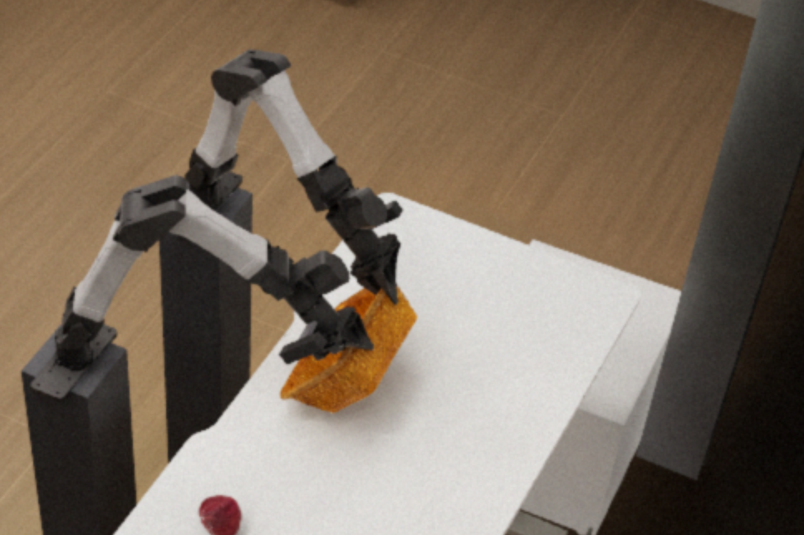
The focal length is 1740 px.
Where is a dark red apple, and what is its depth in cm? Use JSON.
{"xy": [216, 514], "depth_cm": 303.9}
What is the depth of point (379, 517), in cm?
314.6
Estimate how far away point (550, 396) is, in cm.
337.0
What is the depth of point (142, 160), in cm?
491.3
